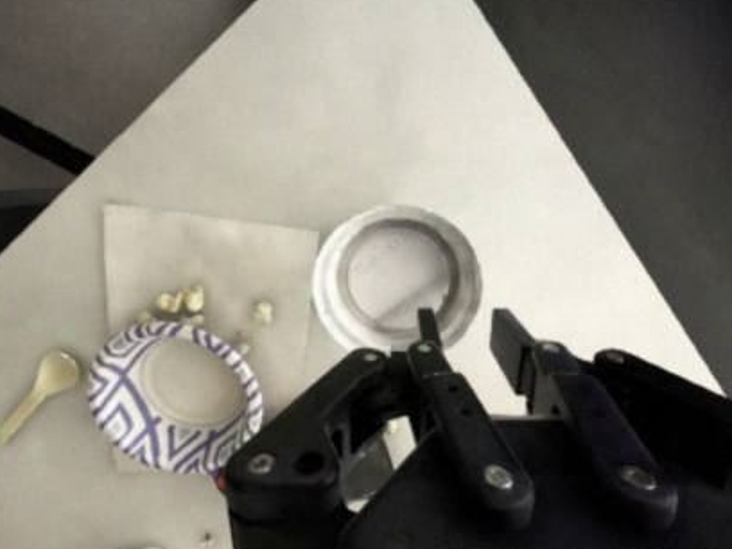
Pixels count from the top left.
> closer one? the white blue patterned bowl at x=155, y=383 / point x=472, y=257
point x=472, y=257
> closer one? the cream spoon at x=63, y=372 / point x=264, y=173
point x=264, y=173
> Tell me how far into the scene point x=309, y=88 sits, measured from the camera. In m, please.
about 0.275 meters
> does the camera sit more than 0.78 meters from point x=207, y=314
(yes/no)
no
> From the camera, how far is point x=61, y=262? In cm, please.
about 33.6 centimeters
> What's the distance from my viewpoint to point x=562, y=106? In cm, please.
about 48.8 centimeters
